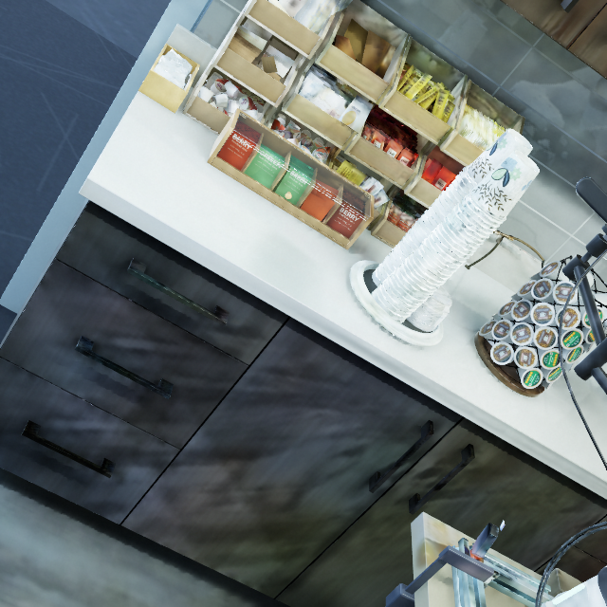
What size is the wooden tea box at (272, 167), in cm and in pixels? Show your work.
Actual size ≈ 36.7 cm
Edges: (220, 133), (365, 228)
Size in pixels = √((365 - 220)² + (228 - 133)²) = 173 px
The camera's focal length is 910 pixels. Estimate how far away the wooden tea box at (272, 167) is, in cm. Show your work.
Distance from the camera = focal length × actual size / size in pixels = 910 × 36.7 / 173 = 193.0 cm
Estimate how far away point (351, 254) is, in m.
1.988
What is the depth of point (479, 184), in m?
1.714
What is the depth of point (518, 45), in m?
2.038
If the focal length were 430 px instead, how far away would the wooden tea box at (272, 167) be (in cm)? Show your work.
Distance from the camera = focal length × actual size / size in pixels = 430 × 36.7 / 173 = 91.2 cm
